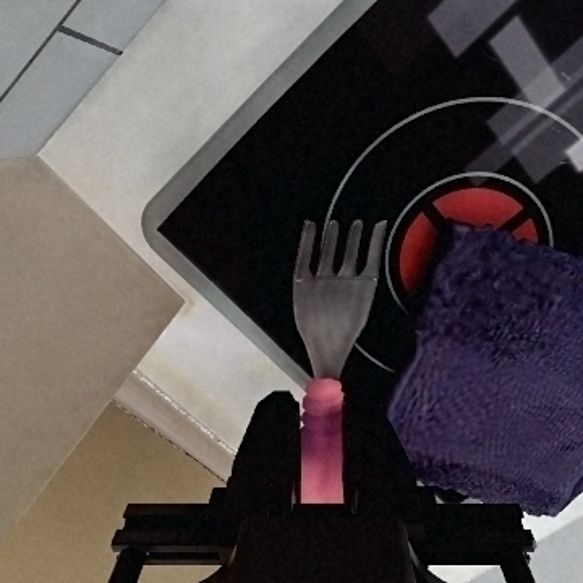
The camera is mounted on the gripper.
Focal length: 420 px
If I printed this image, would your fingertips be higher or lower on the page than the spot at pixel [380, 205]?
lower
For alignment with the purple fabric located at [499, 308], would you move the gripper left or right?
right
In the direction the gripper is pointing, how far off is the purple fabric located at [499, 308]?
0.020 m
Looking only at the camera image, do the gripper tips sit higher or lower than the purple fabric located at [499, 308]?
lower
